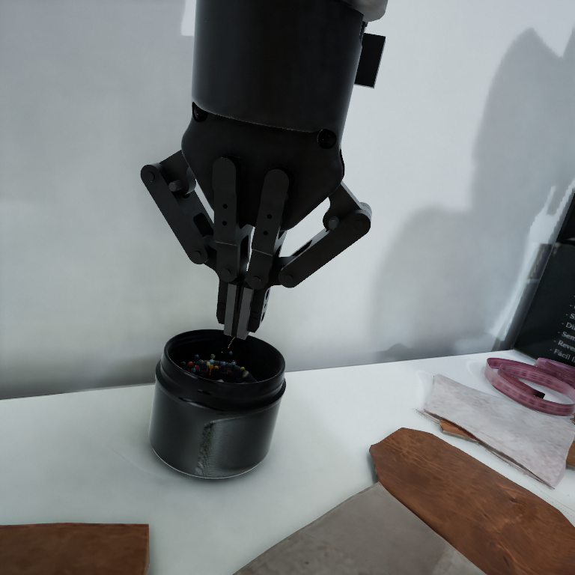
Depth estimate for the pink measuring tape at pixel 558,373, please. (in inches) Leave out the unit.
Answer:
20.9
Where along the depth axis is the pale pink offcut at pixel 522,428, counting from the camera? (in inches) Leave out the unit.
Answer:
15.1
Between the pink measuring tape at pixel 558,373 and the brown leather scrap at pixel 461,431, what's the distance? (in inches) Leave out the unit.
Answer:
10.5
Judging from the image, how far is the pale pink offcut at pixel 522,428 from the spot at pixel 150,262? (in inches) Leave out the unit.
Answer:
14.9
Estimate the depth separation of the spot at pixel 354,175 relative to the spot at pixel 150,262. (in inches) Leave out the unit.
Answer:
2.9
